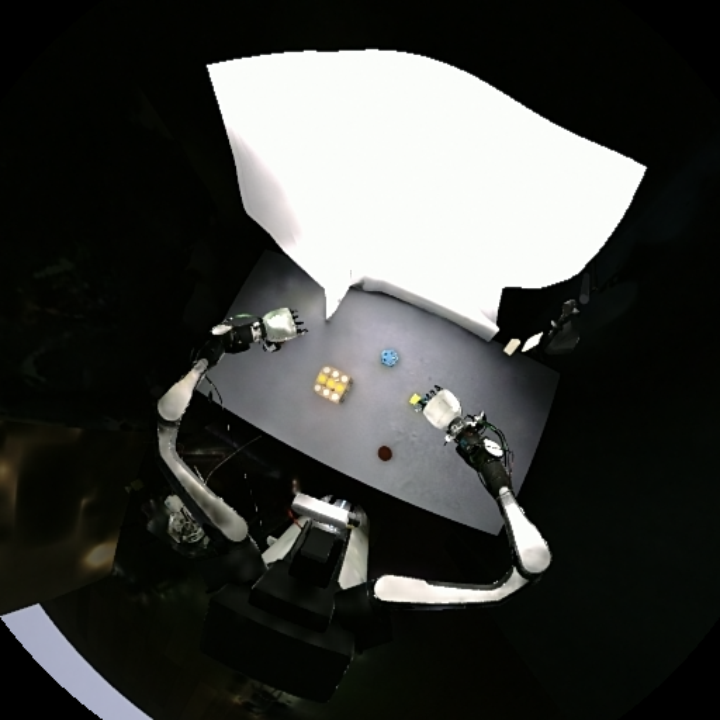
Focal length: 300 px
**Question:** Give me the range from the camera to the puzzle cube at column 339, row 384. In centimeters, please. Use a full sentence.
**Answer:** From the lens, the puzzle cube at column 339, row 384 is about 88.0 centimeters away.

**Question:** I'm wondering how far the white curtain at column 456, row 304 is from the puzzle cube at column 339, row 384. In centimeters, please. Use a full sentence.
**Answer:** From the puzzle cube at column 339, row 384 to the white curtain at column 456, row 304 it is 41.1 centimeters.

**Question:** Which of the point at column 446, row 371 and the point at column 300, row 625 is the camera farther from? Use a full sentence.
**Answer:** Of the two, the point at column 446, row 371 and the point at column 300, row 625, the farther is the point at column 446, row 371.

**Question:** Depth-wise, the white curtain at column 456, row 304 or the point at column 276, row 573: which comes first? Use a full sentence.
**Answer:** Of the white curtain at column 456, row 304 and the point at column 276, row 573, the shallower in depth is the point at column 276, row 573.

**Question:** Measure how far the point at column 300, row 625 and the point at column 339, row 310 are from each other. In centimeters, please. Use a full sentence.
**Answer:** A string stretched from the point at column 300, row 625 to the point at column 339, row 310 would measure 90.1 centimeters.

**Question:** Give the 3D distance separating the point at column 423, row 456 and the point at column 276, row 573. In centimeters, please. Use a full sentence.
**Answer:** As the crow flies, the point at column 423, row 456 to the point at column 276, row 573 is 56.7 centimeters.

